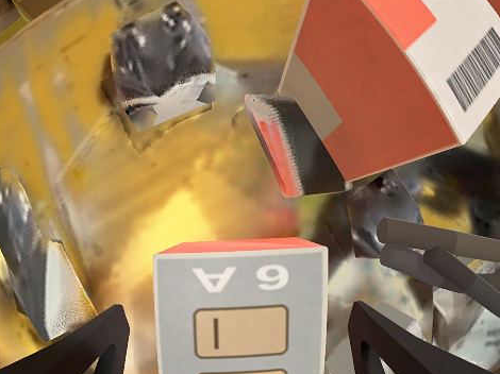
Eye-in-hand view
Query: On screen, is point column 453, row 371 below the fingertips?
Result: Yes
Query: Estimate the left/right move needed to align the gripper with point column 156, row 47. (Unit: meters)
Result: Left by 0.033 m
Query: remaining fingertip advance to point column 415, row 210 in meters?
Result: 0.036 m
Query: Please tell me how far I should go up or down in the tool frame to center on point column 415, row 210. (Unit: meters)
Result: Up by 0.026 m
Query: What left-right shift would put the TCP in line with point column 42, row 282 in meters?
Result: Left by 0.087 m
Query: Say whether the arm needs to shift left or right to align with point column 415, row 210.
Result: Right
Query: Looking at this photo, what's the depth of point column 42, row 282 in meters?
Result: 0.118 m
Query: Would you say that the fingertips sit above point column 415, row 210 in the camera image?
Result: No
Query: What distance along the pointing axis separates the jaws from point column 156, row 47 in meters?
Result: 0.050 m
